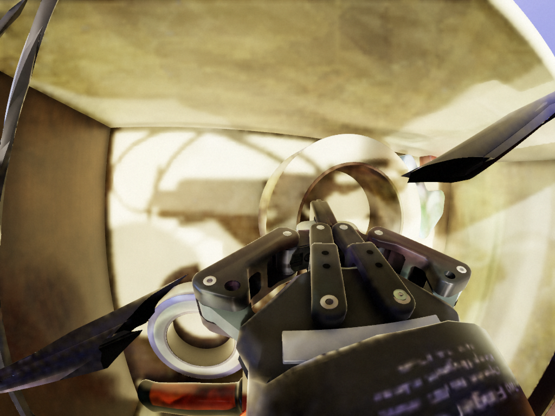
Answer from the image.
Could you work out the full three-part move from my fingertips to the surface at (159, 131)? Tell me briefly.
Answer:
4.7 inches to the left, 2.4 inches up and 0.7 inches forward from the fingertips.
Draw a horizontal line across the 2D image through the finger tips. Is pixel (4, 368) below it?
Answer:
Yes.
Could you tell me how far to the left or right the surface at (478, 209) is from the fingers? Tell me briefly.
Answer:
6.7 inches to the right, roughly.
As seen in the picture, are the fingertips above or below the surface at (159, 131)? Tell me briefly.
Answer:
The fingertips appear below the surface at (159, 131) in the picture.
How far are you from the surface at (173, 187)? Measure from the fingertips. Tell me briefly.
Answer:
4.3 inches in a straight line.
